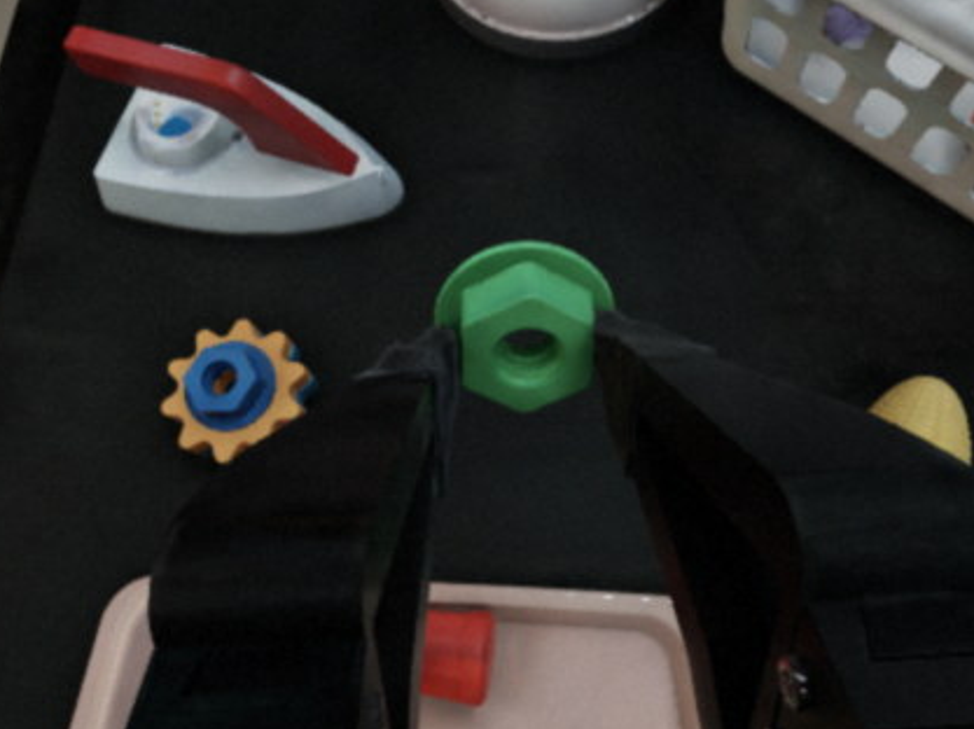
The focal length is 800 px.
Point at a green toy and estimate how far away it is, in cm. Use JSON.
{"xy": [536, 290], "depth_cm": 13.8}
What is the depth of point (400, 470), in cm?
9.3
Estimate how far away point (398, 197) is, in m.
0.336
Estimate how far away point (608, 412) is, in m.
0.139
